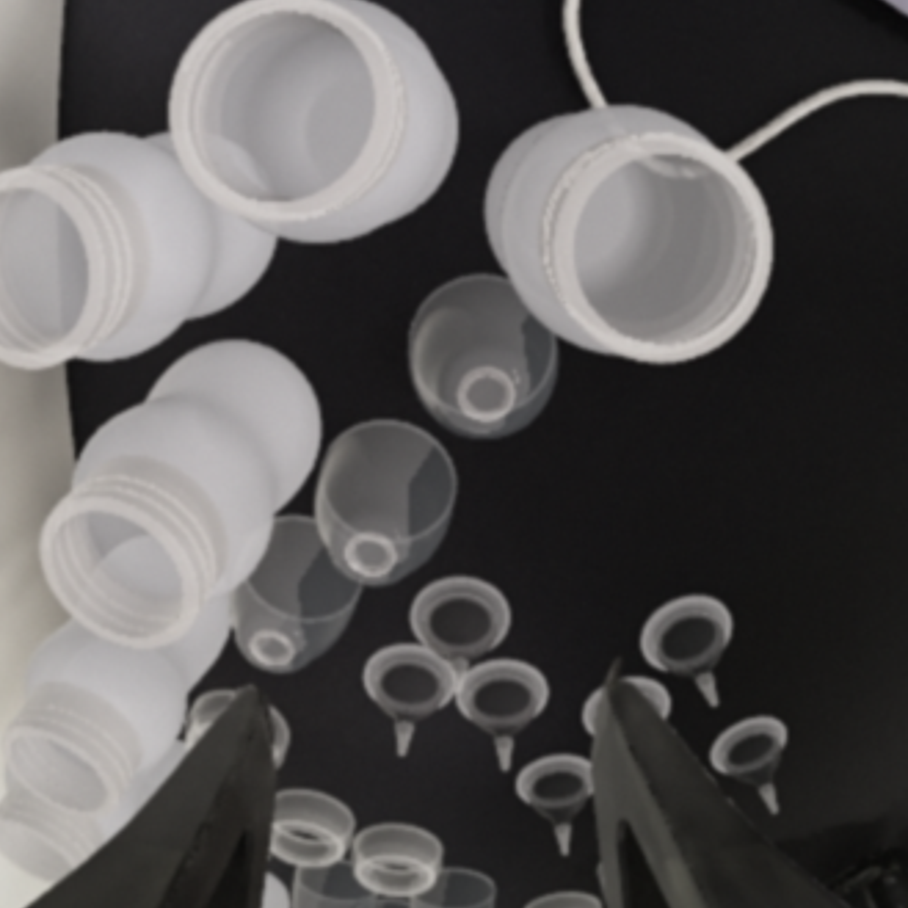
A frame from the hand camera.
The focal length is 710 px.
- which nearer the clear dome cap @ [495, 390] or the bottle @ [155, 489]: the bottle
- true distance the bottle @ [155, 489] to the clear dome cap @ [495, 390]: 8.3 cm
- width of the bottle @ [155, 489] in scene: 4.6 cm
